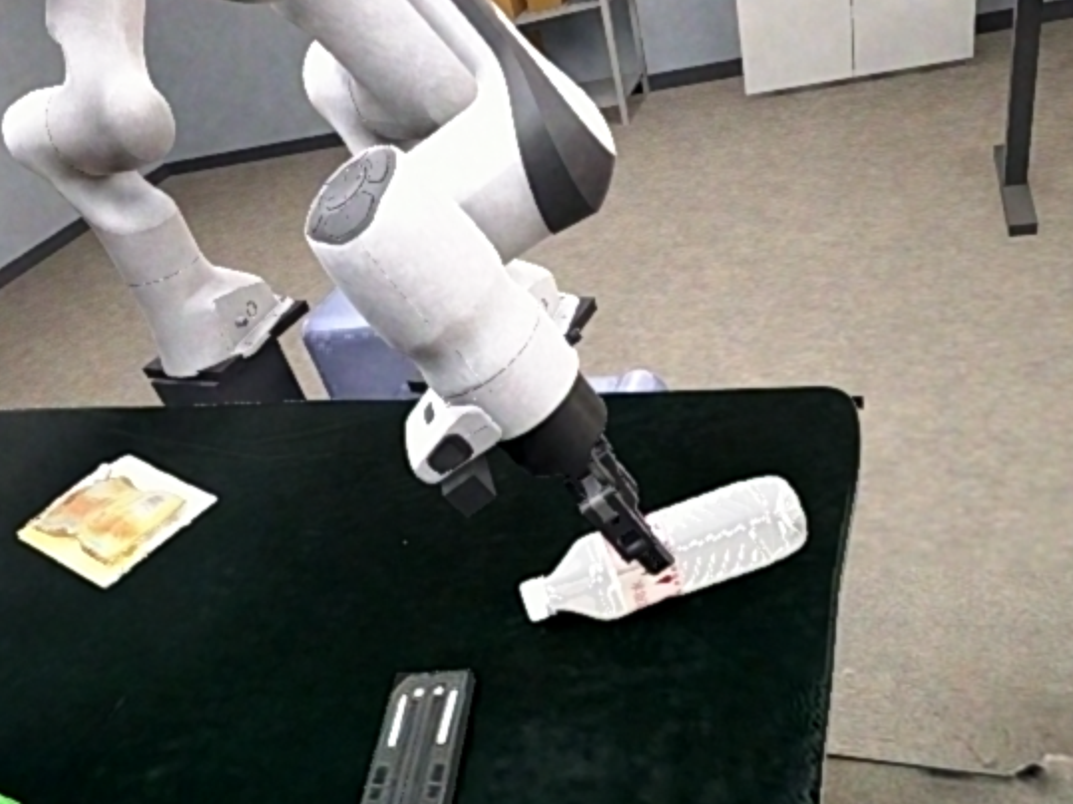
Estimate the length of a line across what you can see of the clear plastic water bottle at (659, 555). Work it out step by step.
True size ≈ 21.2 cm
Edge pixels: (541, 597), (799, 507)
Size in pixels = √((799 − 541)² + (597 − 507)²) = 273 px
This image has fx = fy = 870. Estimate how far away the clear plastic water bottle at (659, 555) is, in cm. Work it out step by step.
Depth = focal length × true size ÷ size in pixels = 870 × 21.2 ÷ 273 = 67.6 cm
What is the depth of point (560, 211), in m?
0.55
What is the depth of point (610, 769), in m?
0.60
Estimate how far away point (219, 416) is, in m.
1.16
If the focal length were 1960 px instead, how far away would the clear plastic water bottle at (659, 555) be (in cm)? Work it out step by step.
Depth = focal length × true size ÷ size in pixels = 1960 × 21.2 ÷ 273 = 152.2 cm
